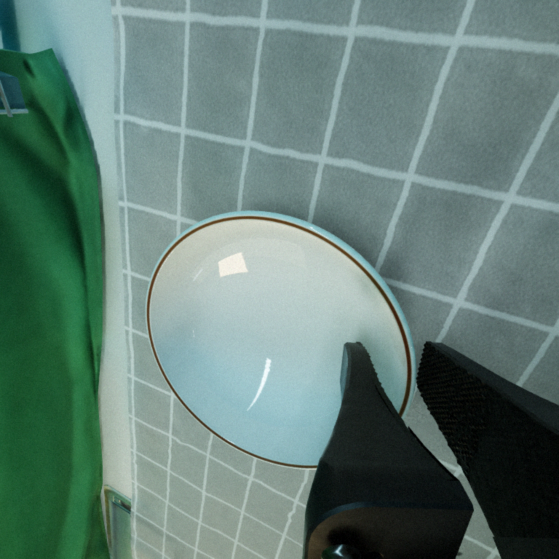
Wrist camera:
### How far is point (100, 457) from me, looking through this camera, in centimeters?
Estimated at 29.8 cm.

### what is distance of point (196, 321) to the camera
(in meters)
Its depth is about 0.167 m.

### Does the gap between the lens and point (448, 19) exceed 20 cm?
No.

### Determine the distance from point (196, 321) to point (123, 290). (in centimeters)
Somewhere around 8.1 cm.

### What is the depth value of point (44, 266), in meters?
Roughly 0.186 m.

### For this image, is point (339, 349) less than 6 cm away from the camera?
No.

